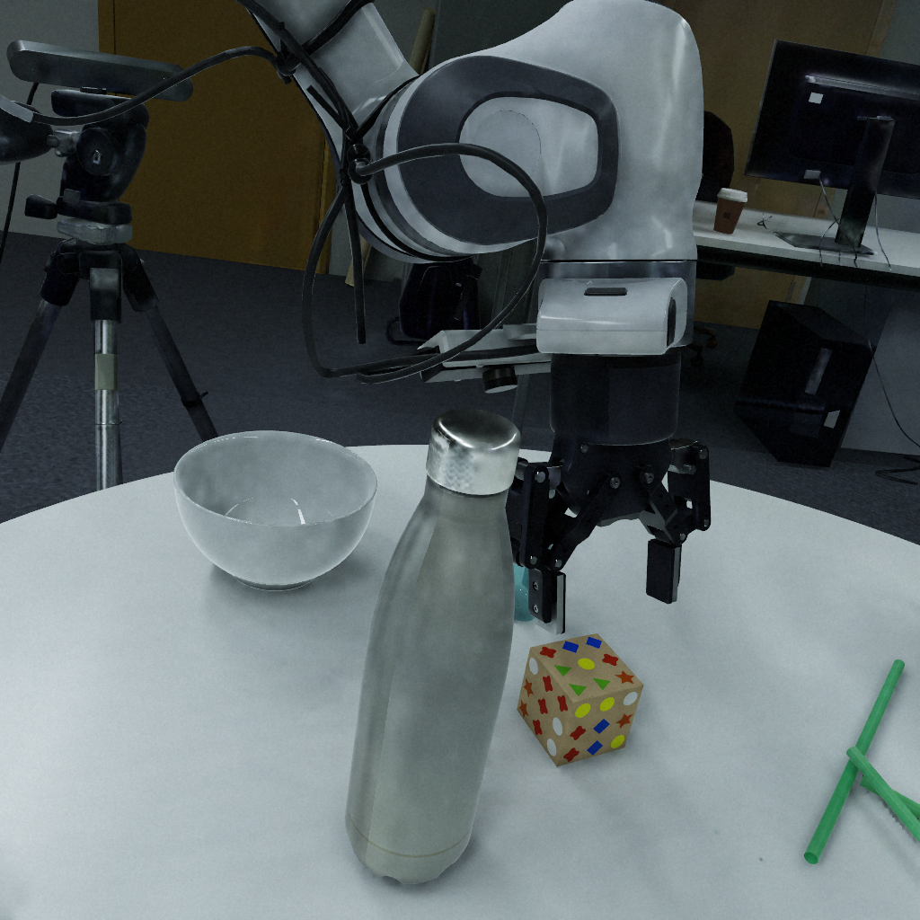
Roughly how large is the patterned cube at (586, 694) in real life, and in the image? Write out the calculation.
Actual span ≈ 8.5 cm
Edges: (519, 713), (639, 680)
Span in the image = √((639 - 519)² + (713 - 680)²) = 124 px
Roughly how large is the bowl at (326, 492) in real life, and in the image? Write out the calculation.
Actual span ≈ 13.8 cm
Edges: (179, 510), (372, 510)
Span in the image = 372 - 179 = 193 px
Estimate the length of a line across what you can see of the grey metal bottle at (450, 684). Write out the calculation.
Actual span ≈ 6.7 cm
Edges: (363, 670), (502, 693)
Span in the image = √((502 - 363)² + (693 - 670)²) = 141 px
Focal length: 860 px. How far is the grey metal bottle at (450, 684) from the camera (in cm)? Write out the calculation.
Distance from the camera = focal length · actual span / span in the image = 860 · 6.7 / 141 = 40.9 cm
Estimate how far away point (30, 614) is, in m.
0.597
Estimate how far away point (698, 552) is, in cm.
81.3
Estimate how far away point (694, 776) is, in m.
0.551
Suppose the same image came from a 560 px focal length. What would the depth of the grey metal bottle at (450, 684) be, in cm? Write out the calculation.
Distance from the camera = focal length · actual span / span in the image = 560 · 6.7 / 141 = 26.6 cm
